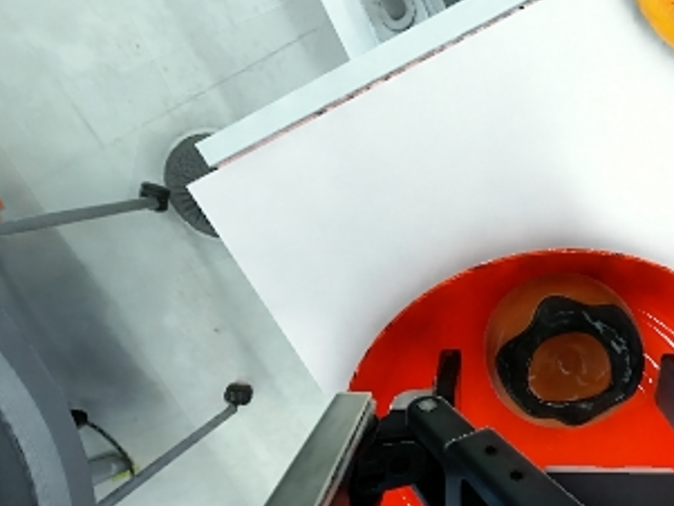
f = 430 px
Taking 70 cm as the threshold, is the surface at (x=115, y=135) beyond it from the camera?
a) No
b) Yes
b

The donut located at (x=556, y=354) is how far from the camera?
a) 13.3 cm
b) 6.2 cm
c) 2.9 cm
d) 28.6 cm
a

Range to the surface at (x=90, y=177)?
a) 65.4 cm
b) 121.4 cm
b

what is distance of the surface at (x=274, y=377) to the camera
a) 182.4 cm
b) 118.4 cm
b

